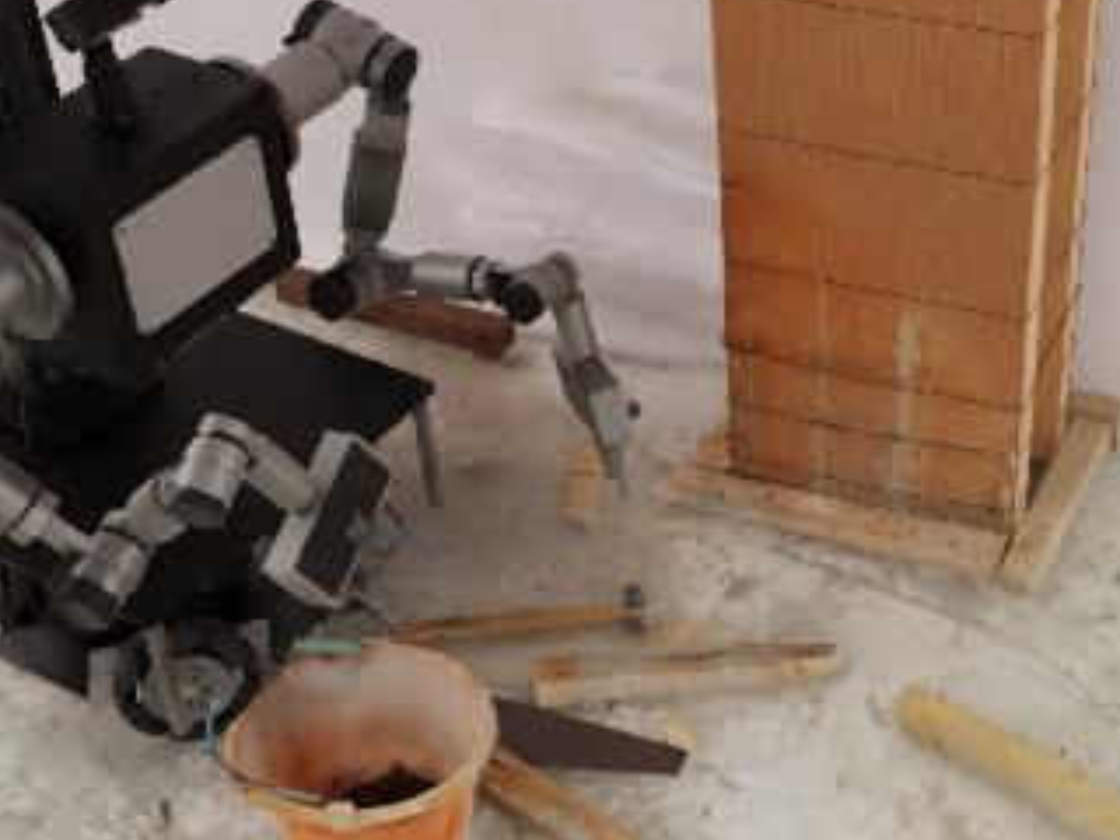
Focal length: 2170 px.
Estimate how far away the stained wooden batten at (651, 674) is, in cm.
266.8
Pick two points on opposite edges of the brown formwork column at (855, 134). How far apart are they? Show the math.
Physical size: about 46.9 cm
Opposite edges: (717, 134), (1092, 134)
Apparent size = 1092 - 717 = 375 px
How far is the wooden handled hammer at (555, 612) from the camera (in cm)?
277.3
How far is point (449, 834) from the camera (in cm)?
238.7
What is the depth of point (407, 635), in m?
2.752
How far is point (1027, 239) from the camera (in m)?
2.566
